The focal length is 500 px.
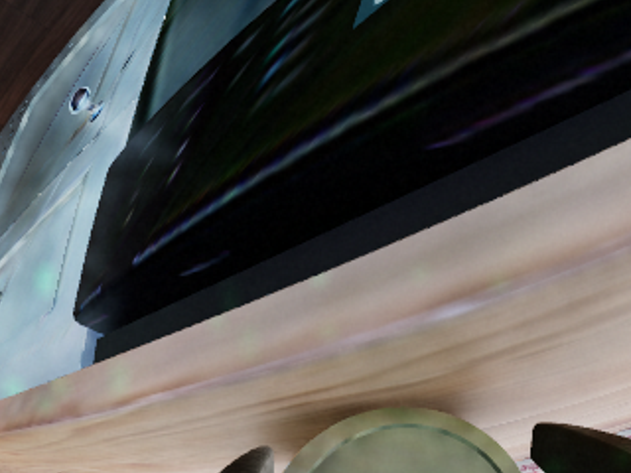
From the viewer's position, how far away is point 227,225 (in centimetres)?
19.0

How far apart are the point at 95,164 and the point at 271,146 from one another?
277mm

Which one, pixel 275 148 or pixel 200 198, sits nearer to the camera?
pixel 275 148

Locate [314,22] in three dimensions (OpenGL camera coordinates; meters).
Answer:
(0.000, 0.086, -0.189)

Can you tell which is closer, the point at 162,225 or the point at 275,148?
the point at 275,148

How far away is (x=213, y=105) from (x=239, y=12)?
13.2 cm

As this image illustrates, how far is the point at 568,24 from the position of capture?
0.12 meters

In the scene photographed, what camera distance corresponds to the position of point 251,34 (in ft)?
0.75

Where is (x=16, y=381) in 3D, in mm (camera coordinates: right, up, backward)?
(-228, -111, -326)

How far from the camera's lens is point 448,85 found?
0.14m

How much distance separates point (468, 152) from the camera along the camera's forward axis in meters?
0.16

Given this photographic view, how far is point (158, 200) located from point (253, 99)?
67mm

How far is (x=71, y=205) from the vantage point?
1.334 feet

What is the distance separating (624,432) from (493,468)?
0.853ft

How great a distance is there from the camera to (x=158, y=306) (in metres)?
0.25

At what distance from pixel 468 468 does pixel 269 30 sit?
7.81 inches

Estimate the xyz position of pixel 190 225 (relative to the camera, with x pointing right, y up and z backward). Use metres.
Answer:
(-0.049, 0.004, -0.192)

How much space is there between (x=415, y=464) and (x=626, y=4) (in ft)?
0.51

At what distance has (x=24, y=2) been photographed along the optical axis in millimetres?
905

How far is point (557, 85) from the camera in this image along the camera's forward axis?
134 mm
